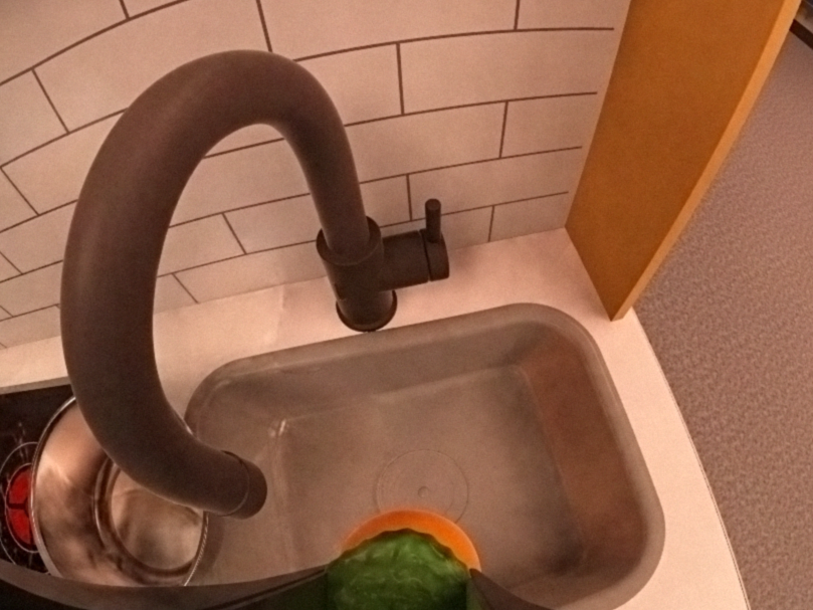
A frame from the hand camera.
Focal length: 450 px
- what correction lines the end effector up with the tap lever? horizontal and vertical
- 0.7 cm right, 4.1 cm up
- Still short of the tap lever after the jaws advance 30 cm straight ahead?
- no
